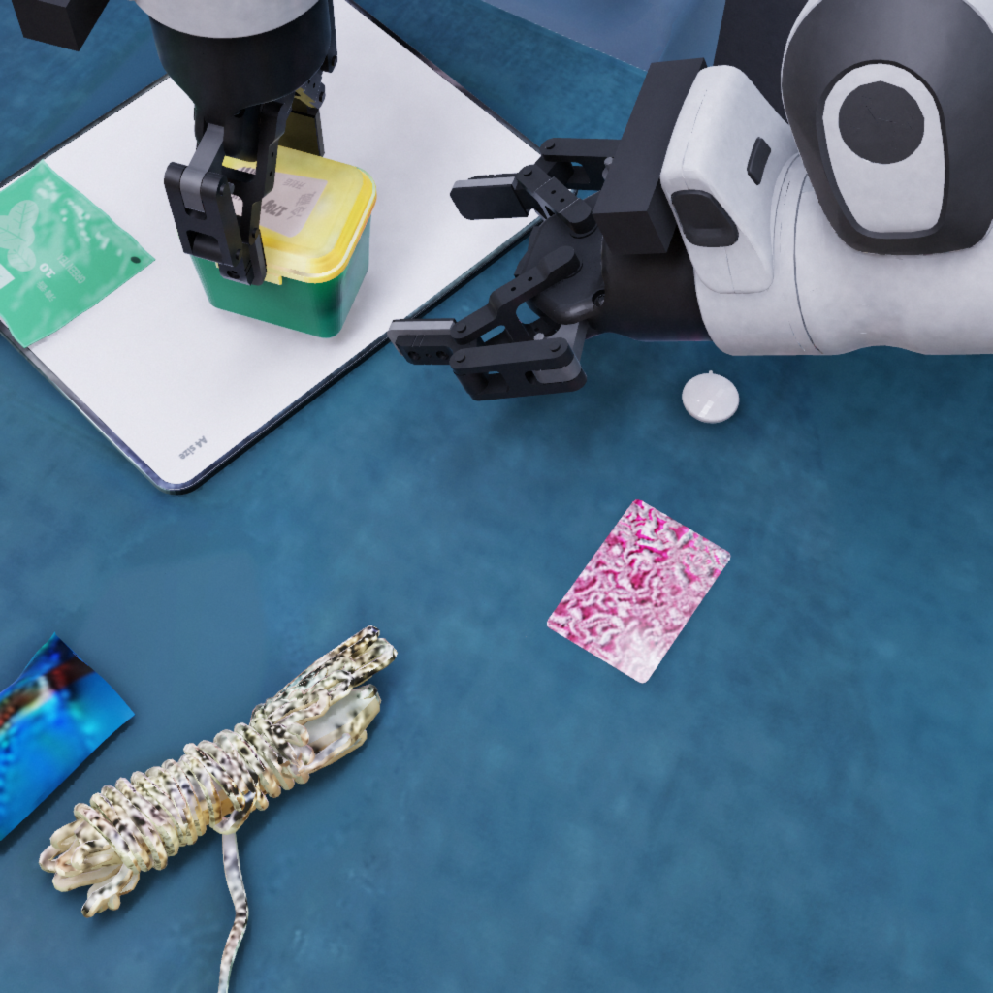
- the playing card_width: 56 millimeters.
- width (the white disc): 29 millimeters.
